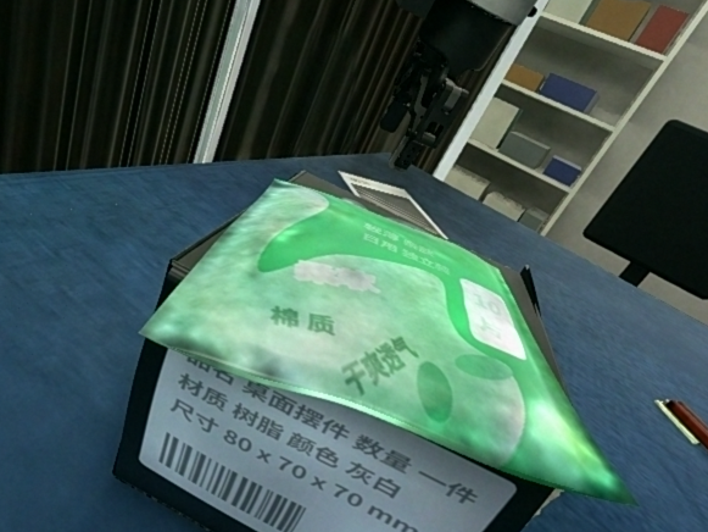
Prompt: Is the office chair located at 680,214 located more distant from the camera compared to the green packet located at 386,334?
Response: Yes

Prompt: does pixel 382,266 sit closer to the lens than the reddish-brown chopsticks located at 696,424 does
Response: Yes

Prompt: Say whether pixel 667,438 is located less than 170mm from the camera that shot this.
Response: No

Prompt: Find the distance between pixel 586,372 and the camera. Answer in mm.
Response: Pixel 586,372 sits about 341mm away.

